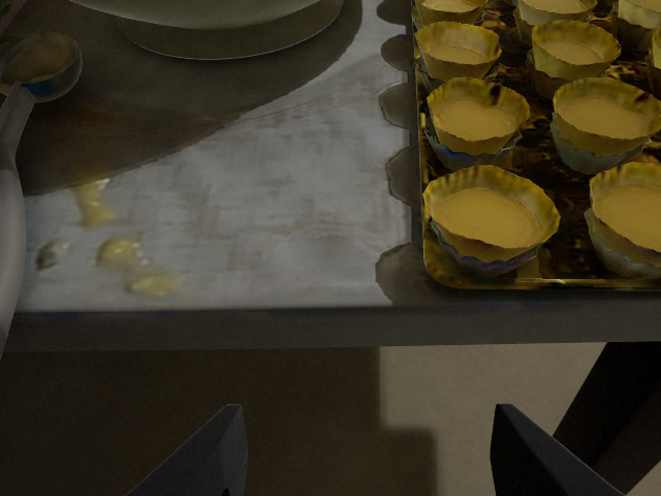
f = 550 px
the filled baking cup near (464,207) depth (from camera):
189 millimeters
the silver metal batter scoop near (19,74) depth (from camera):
288 millimeters
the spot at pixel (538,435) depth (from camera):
87 millimeters
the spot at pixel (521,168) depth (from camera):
226 millimeters
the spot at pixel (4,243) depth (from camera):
201 millimeters
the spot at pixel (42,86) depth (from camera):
263 millimeters
